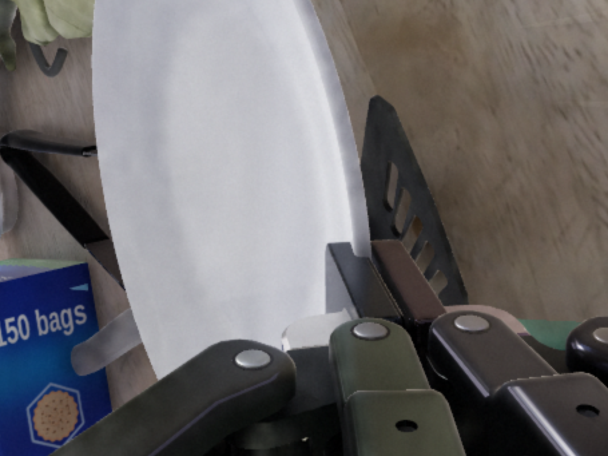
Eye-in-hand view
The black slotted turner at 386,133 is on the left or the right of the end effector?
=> right
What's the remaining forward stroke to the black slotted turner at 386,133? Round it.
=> approx. 9 cm
